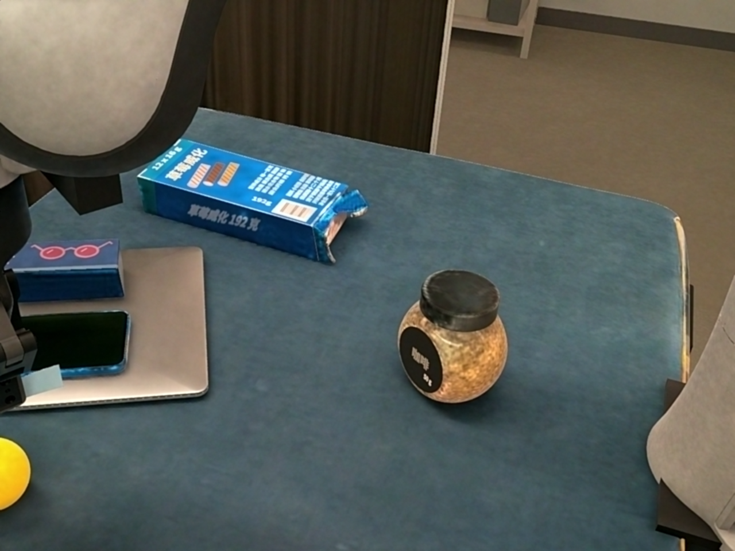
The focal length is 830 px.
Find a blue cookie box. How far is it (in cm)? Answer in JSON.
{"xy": [200, 176], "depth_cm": 90.9}
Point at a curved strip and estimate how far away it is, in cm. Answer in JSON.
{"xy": [37, 380], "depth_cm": 54.6}
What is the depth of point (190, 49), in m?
0.308
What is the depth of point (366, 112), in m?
1.585
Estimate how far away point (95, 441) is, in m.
0.646
